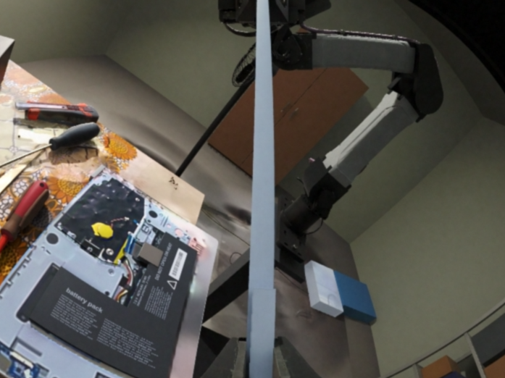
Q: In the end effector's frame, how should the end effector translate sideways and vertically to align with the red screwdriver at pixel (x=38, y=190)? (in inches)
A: left by 9.7in, up by 0.8in
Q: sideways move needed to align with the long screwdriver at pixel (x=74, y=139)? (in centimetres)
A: left by 27.3cm
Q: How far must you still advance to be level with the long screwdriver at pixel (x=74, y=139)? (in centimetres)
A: 29.6cm
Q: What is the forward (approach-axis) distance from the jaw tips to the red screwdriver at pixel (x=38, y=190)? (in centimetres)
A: 17.6cm
